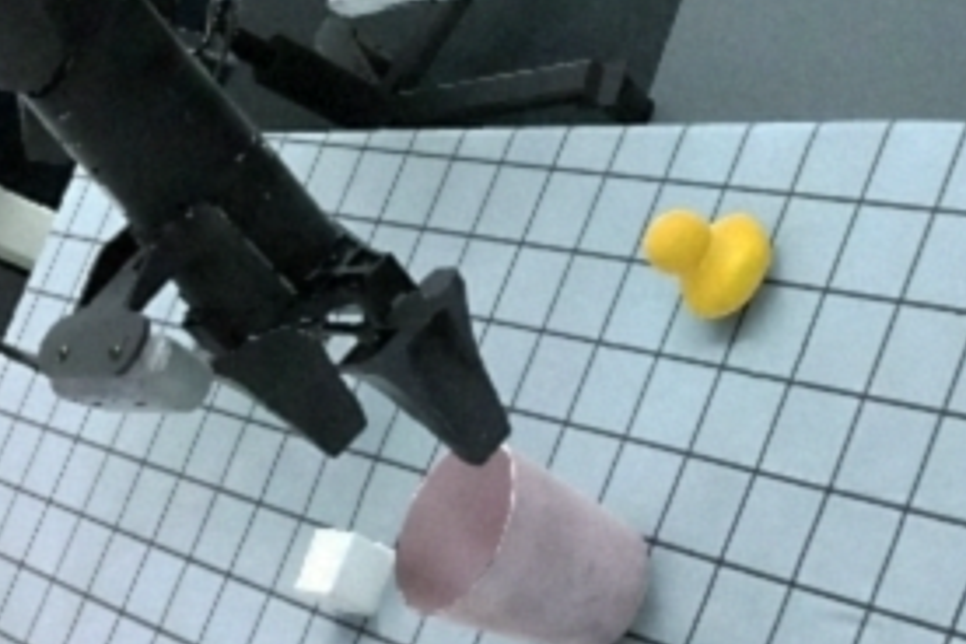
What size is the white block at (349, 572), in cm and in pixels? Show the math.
Physical size ~ 4.0 cm
Endpoints: (306, 556), (384, 585)
Size in the image = sqrt((384 - 306)**2 + (585 - 556)**2) = 83 px
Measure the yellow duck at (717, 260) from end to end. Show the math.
Physical size ~ 4.9 cm
Endpoints: (670, 213), (752, 295)
Size in the image = sqrt((752 - 670)**2 + (295 - 213)**2) = 116 px
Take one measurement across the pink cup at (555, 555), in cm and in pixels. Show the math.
Physical size ~ 10.3 cm
Endpoints: (406, 515), (647, 580)
Size in the image = sqrt((647 - 406)**2 + (580 - 515)**2) = 250 px
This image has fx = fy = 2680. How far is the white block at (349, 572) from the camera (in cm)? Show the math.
Depth = focal length * physical size / size in the image = 2680 * 4.0 / 83 = 129.2 cm
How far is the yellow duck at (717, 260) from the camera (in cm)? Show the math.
Depth = focal length * physical size / size in the image = 2680 * 4.9 / 116 = 113.2 cm
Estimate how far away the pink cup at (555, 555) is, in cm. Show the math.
Depth = focal length * physical size / size in the image = 2680 * 10.3 / 250 = 110.4 cm
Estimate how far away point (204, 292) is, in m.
0.99
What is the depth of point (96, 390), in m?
0.95
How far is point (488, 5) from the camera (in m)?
2.92
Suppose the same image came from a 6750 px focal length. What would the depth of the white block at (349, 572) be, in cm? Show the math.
Depth = focal length * physical size / size in the image = 6750 * 4.0 / 83 = 325.3 cm
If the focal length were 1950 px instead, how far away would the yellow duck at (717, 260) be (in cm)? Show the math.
Depth = focal length * physical size / size in the image = 1950 * 4.9 / 116 = 82.4 cm
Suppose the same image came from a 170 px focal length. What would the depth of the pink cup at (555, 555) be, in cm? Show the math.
Depth = focal length * physical size / size in the image = 170 * 10.3 / 250 = 7.0 cm
